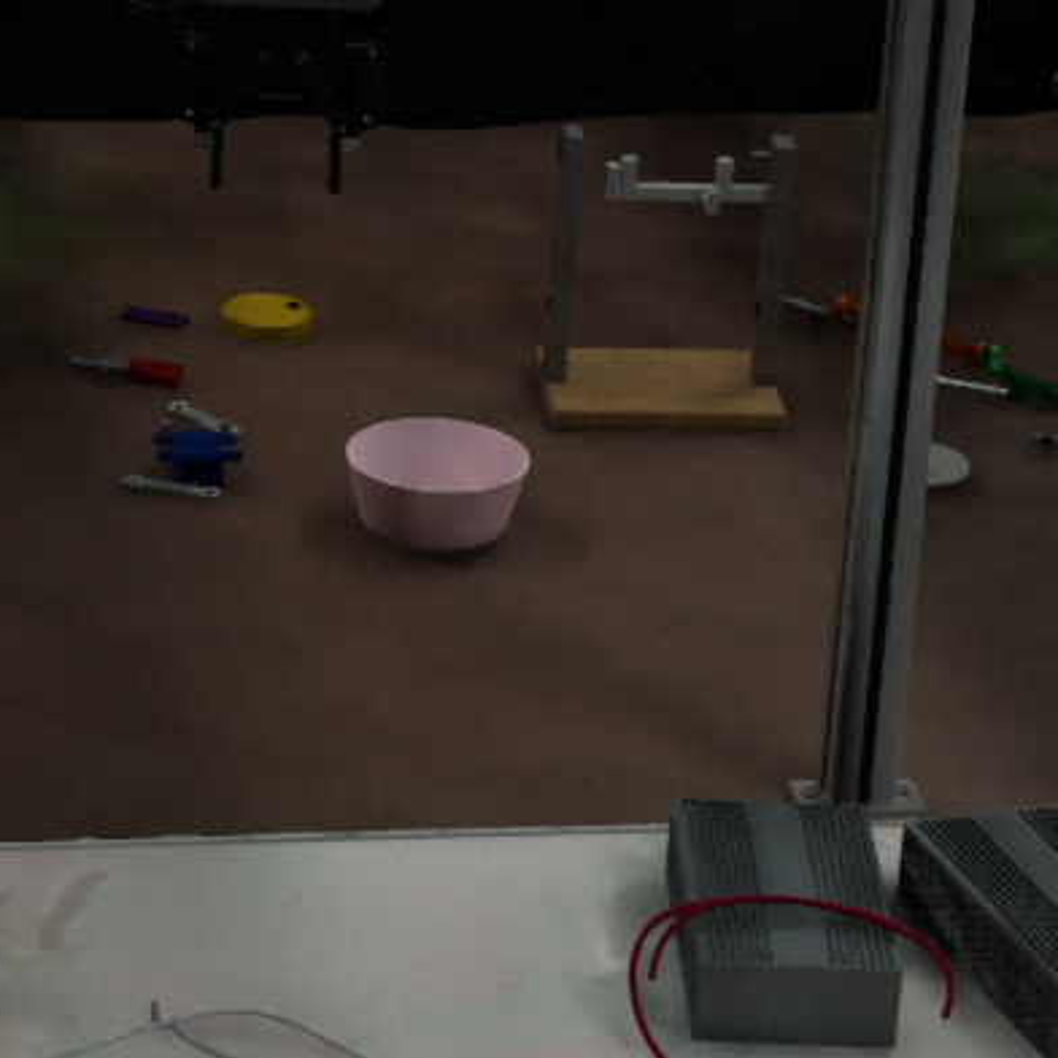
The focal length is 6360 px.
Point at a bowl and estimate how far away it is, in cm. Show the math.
Pixel: (425, 497)
Opposite edges: (354, 484), (520, 484)
Size in pixels = 520 - 354 = 166 px
Real size ≈ 10.8 cm
Distance from the camera = focal length × real size / size in pixels = 6360 × 10.8 / 166 = 413.8 cm
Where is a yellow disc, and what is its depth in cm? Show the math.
Pixel: (265, 317)
Opposite edges: (221, 318), (310, 318)
Size in pixels = 310 - 221 = 89 px
Real size ≈ 6.2 cm
Distance from the camera = focal length × real size / size in pixels = 6360 × 6.2 / 89 = 443.1 cm
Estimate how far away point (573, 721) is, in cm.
390.8
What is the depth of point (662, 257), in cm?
461.1
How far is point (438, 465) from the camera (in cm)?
420.0
